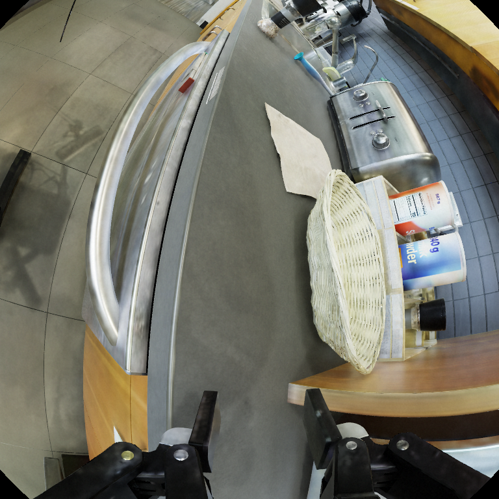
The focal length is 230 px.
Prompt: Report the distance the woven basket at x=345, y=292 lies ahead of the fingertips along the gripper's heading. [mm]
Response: 192 millimeters.

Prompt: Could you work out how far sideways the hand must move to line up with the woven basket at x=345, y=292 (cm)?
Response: Right: 12.5 centimeters.

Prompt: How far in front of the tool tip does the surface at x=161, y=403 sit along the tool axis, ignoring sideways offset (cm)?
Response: 1.5 centimeters.

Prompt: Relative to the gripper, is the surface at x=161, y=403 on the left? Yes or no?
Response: Yes.

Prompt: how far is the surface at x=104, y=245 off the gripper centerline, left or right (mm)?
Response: Left: 133 millimeters.

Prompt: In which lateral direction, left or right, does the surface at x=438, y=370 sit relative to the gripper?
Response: Right.

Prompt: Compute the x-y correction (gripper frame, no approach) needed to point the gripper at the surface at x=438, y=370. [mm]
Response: Right: 181 millimeters, down: 44 millimeters.

